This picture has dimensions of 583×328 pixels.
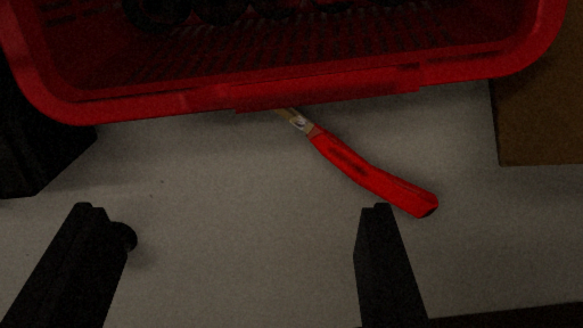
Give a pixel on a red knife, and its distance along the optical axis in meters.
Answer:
[415, 196], 0.279 meters

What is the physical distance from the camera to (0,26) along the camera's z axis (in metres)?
0.15

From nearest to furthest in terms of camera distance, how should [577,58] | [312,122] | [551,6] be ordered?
[551,6], [577,58], [312,122]

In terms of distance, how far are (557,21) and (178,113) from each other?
0.16m

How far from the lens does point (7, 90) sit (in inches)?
7.29

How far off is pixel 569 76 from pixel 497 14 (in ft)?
0.15

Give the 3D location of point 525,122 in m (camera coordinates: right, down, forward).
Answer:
(0.124, -0.022, 0.204)

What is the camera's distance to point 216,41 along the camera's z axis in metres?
0.20

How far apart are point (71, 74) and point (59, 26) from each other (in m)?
0.02

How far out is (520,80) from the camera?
194 mm

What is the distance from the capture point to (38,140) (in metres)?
0.20

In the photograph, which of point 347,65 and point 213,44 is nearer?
point 347,65

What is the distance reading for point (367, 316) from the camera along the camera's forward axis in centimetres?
9.1

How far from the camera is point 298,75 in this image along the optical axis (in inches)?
6.32

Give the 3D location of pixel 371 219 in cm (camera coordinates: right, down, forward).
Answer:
(2.0, 1.4, 9.4)

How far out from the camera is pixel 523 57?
159 millimetres

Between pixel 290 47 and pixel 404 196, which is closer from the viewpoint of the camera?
pixel 290 47

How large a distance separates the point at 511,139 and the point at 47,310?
22.5 centimetres
